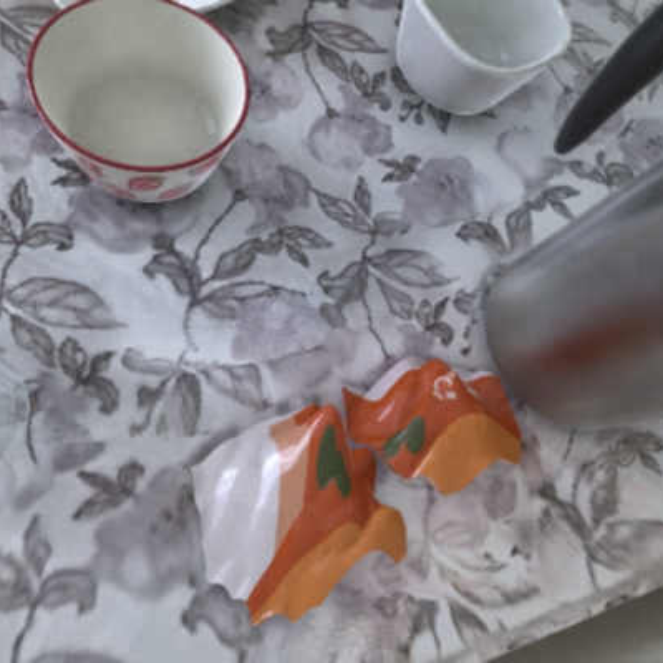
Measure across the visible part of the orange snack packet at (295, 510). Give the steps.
Physical span ≈ 10.2 cm
Opposite edges: (205, 562), (376, 465)
Apparent span = √((376 − 205)² + (562 − 465)²) = 197 px
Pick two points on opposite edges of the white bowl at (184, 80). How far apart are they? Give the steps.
Physical span ≈ 11.7 cm
Opposite edges: (61, 9), (216, 165)
Apparent span = √((216 − 61)² + (165 − 9)²) = 220 px
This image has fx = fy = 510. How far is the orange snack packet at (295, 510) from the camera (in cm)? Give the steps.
Distance from the camera = focal length × physical span / apparent span = 510 × 10.2 / 197 = 26.4 cm
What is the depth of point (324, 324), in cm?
31.5
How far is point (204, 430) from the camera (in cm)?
28.1
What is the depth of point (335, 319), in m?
0.317
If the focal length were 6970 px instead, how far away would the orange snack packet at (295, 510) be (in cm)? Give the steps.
Distance from the camera = focal length × physical span / apparent span = 6970 × 10.2 / 197 = 360.9 cm
